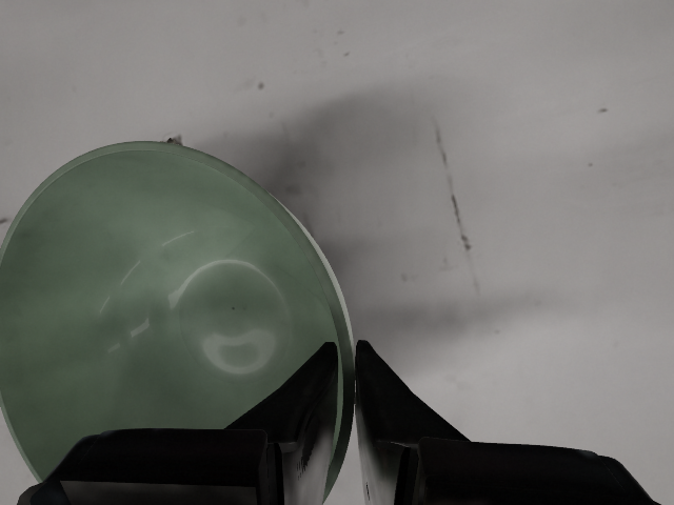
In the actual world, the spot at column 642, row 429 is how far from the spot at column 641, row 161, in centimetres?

11.1 centimetres.

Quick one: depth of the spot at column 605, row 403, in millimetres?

177 millimetres.

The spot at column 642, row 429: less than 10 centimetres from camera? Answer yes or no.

No.

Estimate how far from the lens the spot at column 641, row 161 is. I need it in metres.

0.165 metres.

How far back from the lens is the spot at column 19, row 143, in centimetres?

25.4 centimetres.

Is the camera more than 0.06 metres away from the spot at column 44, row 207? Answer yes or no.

Yes.

